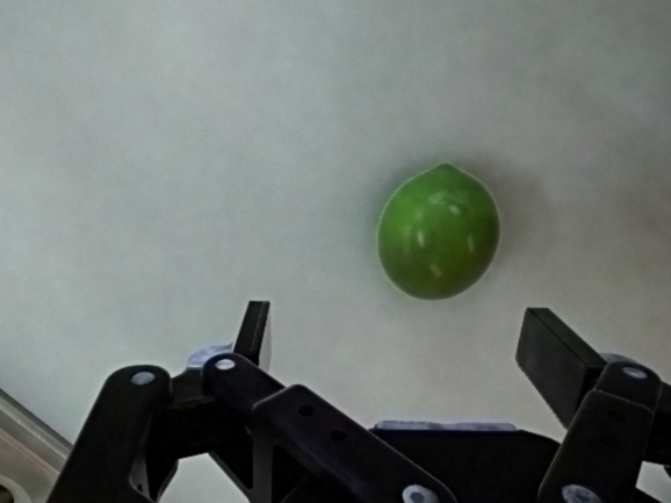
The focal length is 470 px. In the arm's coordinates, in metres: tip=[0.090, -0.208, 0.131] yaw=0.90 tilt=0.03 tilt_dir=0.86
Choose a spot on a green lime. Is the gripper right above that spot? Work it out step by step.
Green lime: at (455, 213)
Spot straight below the gripper: (356, 236)
Gap right in the image ≈ 0.034 m
Gap up in the image ≈ 0.027 m
Image right, in the arm's axes = (cos(yaw), sin(yaw)) = (cos(0.90), sin(0.90)) = (0.622, 0.783)
Image up, in the arm's axes = (-sin(yaw), cos(yaw)) = (-0.783, 0.622)
Move = gap right · image right + gap up · image up = 0.034 · (0.622, 0.783) + 0.027 · (-0.783, 0.622) = (0.000, 0.043) m
New position = tip + move = (0.090, -0.208) + (0.000, 0.043) = (0.090, -0.165) m
Length of the move = √(0.000² + 0.043²) = 0.043 m
Lined up (within 0.02 m)? 0.043 ≥ 0.02, so no
